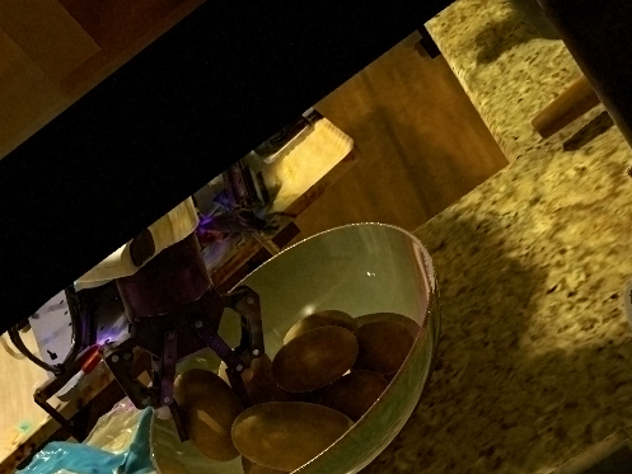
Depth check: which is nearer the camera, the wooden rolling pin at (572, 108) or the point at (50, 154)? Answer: The point at (50, 154)
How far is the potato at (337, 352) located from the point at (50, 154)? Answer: 0.62 metres
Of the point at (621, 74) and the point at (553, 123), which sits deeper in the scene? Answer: The point at (553, 123)
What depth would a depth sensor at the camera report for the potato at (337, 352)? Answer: 1.09 metres
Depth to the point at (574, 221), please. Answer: 1.15 metres
